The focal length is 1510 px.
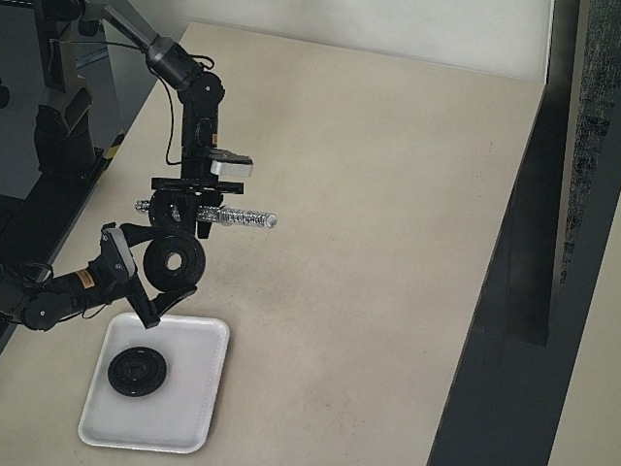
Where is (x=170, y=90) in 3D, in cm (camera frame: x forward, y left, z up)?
(282.8, 26.3, 26.7)

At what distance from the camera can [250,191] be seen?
263.0 centimetres

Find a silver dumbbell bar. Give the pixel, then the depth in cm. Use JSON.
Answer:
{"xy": [229, 215], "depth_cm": 230.1}

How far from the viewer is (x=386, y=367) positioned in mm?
2346

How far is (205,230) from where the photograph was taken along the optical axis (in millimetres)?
2385

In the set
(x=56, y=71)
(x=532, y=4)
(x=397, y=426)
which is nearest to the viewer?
(x=397, y=426)

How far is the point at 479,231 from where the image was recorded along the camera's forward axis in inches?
99.90

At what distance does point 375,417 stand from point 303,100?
74.0cm

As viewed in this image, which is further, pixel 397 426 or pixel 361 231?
pixel 361 231

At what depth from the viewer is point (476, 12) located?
107.27 inches

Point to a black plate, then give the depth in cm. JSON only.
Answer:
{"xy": [155, 275], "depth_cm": 221.3}

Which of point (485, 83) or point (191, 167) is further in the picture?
point (485, 83)

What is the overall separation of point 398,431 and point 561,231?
1008mm

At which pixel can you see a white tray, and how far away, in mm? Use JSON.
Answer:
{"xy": [154, 416], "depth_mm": 2297}

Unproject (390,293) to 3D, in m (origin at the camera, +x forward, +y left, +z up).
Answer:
(2.451, -0.130, -0.098)

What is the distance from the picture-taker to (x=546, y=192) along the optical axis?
2988mm

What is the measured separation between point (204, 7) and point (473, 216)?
73.4 centimetres

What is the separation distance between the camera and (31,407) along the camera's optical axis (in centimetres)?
232.5

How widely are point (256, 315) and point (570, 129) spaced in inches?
32.29

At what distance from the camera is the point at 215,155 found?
2.316 metres
